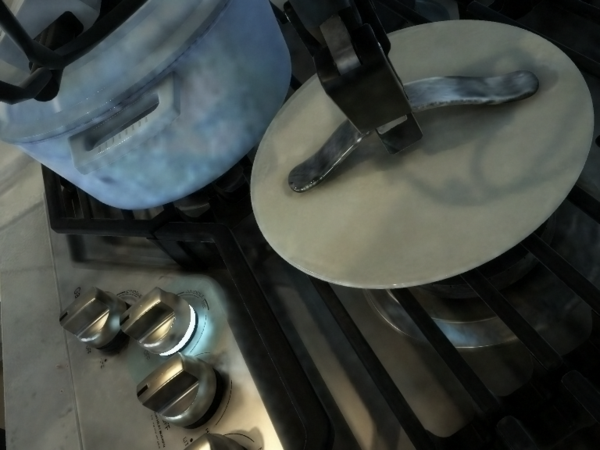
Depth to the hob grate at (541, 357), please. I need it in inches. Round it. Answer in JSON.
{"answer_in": 11}
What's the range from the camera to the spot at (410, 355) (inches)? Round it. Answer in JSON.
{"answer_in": 15}
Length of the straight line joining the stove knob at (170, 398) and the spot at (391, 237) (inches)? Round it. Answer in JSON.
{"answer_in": 7}
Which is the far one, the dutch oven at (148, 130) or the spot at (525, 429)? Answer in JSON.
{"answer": "dutch oven at (148, 130)"}
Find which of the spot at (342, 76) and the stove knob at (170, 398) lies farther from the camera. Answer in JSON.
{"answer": "stove knob at (170, 398)"}
